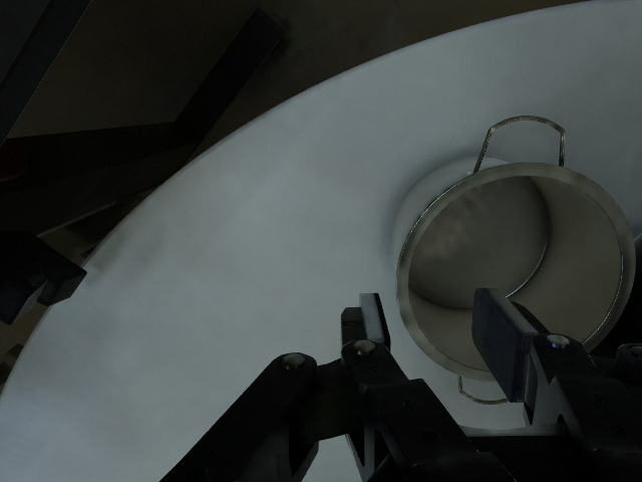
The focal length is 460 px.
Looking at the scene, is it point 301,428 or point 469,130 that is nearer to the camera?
point 301,428

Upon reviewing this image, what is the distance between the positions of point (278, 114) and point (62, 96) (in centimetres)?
89.9

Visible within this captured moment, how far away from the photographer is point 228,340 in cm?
27.9

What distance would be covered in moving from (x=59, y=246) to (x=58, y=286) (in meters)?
0.04

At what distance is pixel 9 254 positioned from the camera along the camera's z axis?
8.87 inches

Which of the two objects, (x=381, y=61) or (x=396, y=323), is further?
(x=396, y=323)

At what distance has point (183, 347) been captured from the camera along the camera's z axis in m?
0.28

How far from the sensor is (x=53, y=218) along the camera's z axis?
51.1 centimetres

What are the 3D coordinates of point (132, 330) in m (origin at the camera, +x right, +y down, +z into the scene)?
(-0.115, 0.055, 0.279)

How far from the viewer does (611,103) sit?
23.5 centimetres

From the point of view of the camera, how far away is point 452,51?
23.0 centimetres

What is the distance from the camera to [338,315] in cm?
27.3

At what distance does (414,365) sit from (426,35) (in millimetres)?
795

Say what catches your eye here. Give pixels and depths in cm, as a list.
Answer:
- tall small steel pot [444,221]: 25.3 cm

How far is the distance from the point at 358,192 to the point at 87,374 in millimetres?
204

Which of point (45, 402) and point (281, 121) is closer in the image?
point (281, 121)

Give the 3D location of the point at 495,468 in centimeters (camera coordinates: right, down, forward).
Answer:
(2.6, 3.4, 6.9)

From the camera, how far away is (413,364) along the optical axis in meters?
0.28
